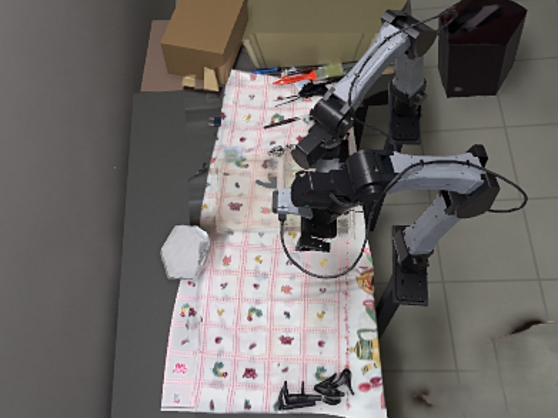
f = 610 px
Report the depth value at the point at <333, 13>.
1.92 meters

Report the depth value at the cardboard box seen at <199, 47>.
1.73 meters

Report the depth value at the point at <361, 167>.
1.09 meters

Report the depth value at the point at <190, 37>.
1.75 meters

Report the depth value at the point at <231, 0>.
1.81 meters

